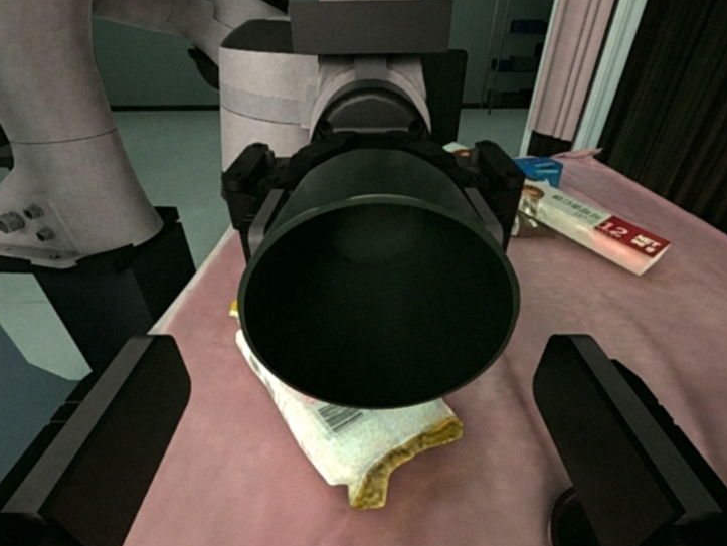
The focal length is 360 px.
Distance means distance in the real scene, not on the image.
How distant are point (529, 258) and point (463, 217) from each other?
17.68 inches

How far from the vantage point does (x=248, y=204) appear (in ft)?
0.516

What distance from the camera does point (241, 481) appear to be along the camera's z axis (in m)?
0.247

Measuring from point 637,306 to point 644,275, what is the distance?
0.250 ft

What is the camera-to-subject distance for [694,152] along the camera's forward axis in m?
0.667

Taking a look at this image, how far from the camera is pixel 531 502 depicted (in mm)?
234

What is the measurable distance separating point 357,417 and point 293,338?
0.147 metres

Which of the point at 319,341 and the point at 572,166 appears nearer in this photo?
the point at 319,341

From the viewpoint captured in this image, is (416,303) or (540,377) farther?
(416,303)

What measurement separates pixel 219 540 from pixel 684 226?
71.3cm

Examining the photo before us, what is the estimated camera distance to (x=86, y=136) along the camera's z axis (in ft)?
1.383

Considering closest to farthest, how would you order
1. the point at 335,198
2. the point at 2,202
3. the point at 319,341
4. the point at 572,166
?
1. the point at 335,198
2. the point at 319,341
3. the point at 2,202
4. the point at 572,166

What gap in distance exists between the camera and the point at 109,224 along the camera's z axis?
465mm

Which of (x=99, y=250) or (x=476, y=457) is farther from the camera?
(x=99, y=250)

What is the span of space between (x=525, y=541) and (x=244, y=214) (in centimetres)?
24.5

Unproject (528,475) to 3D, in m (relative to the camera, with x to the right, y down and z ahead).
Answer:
(0.112, 0.137, 0.248)

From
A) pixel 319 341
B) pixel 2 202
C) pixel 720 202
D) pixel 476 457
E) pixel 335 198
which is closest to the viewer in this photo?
pixel 335 198

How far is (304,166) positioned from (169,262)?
480mm

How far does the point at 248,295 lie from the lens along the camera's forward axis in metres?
0.098

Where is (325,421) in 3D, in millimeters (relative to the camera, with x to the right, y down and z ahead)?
(-26, 100, 246)

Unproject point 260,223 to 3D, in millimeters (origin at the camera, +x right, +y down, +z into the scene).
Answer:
(-35, -17, 123)

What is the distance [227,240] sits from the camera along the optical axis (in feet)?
1.740

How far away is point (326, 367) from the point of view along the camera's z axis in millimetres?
127
